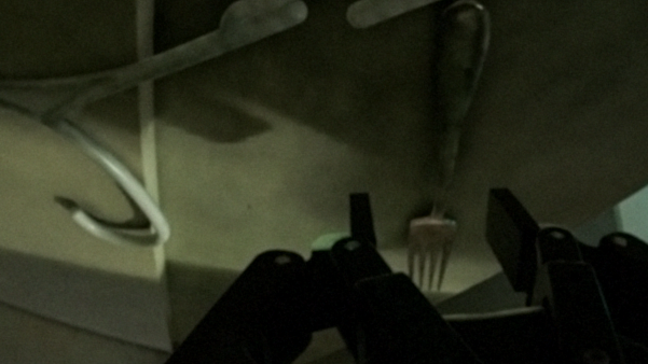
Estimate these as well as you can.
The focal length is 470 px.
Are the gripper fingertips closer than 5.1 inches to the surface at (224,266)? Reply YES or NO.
NO
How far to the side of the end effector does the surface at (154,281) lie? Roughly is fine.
7 inches to the left
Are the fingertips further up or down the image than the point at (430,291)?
up
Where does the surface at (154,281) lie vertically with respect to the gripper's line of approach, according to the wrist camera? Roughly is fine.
4 inches down
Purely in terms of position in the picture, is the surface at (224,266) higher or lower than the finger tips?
lower
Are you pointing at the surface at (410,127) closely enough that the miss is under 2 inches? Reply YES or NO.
YES
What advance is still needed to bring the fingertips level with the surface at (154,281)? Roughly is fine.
5 inches
